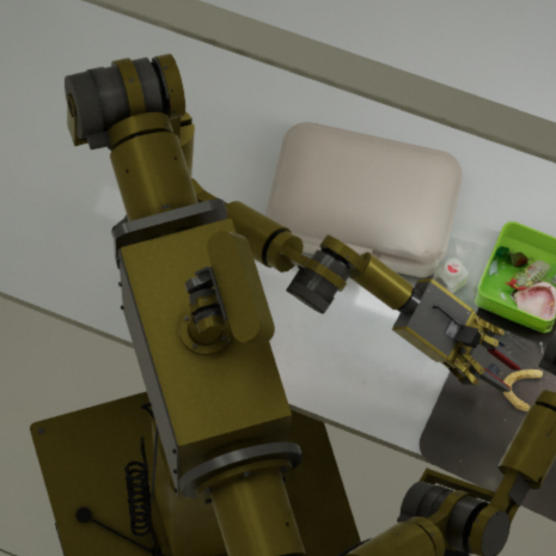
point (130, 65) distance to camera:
14 ft
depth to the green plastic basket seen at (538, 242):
15 ft
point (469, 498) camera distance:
14 ft
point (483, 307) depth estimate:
15 ft
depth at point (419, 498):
14 ft
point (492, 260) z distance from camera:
15 ft
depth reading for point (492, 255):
15 ft
